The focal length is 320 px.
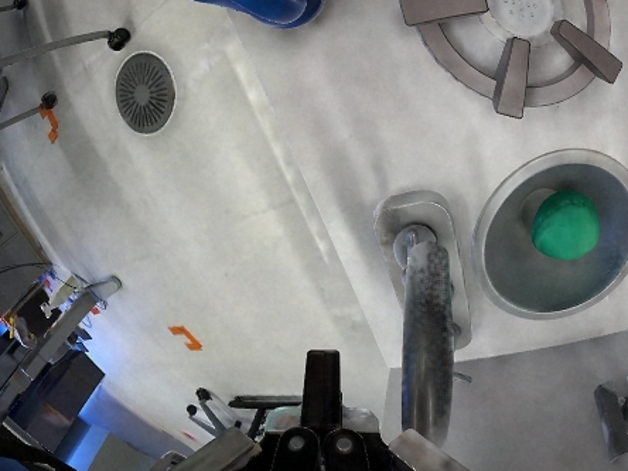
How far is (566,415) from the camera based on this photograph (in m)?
0.184

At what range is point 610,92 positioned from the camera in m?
0.132

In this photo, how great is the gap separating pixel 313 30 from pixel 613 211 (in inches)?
11.14

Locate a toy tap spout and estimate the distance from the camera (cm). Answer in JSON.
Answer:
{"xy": [434, 389], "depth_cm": 9.2}

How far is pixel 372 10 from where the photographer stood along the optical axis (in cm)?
16.2

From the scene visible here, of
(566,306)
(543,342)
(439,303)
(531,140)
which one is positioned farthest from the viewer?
(543,342)

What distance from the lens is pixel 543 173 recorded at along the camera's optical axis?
0.729 feet

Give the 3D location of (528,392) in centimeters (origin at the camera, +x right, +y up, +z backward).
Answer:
(20.1, -14.3, -22.4)

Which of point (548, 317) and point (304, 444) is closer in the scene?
point (304, 444)

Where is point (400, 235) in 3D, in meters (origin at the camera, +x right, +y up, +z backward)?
(0.058, 0.000, -0.208)

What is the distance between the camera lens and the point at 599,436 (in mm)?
149

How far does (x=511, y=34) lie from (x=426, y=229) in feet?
0.455

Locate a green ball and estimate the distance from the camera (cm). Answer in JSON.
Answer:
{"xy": [555, 221], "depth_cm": 20.4}

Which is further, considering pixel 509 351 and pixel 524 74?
pixel 509 351

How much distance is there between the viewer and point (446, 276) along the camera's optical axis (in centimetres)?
11.9

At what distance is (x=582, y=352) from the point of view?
0.223 metres

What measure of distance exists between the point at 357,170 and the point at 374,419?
0.562 ft

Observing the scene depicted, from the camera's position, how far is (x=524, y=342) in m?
0.257

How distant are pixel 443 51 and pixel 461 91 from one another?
3.0cm
